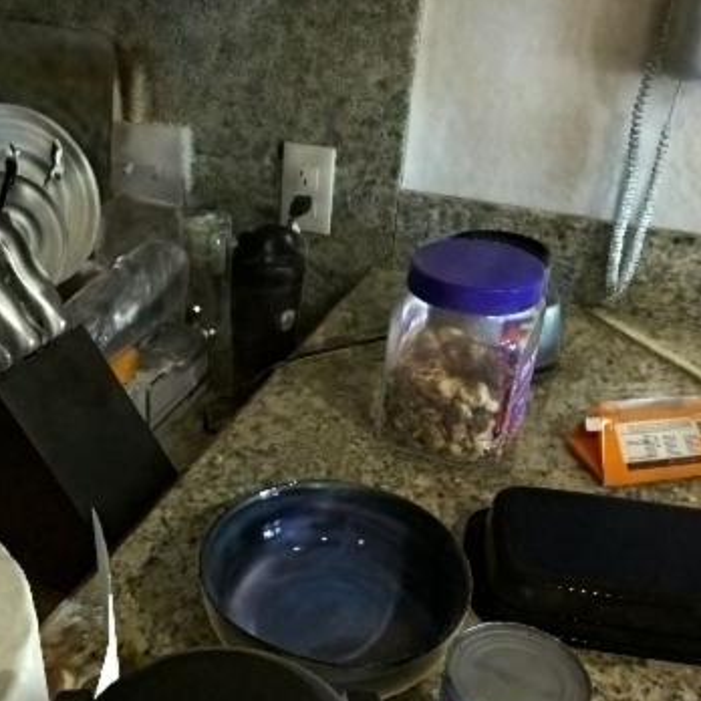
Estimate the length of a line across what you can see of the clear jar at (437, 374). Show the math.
True span ≈ 13.3 cm
Opposite edges: (382, 368), (529, 386)
Span in the image = sqrt((529 - 382)^2 + (386 - 368)^2) = 148 px
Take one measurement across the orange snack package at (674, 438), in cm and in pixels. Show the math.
True span ≈ 7.4 cm
Opposite edges: (671, 397), (677, 477)
Span in the image = sqrt((677 - 671)^2 + (477 - 397)^2) = 80 px
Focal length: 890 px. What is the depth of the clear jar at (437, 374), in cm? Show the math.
Distance from the camera = focal length * true span / span in the image = 890 * 13.3 / 148 = 80.0 cm
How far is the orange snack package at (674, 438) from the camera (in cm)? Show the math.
Distance from the camera = focal length * true span / span in the image = 890 * 7.4 / 80 = 82.3 cm
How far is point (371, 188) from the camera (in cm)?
114.4
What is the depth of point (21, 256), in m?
0.803
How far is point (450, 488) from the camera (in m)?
0.787
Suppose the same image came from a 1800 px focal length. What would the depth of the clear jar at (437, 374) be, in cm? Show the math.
Distance from the camera = focal length * true span / span in the image = 1800 * 13.3 / 148 = 161.8 cm
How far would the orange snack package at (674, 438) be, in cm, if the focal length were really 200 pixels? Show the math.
Distance from the camera = focal length * true span / span in the image = 200 * 7.4 / 80 = 18.5 cm
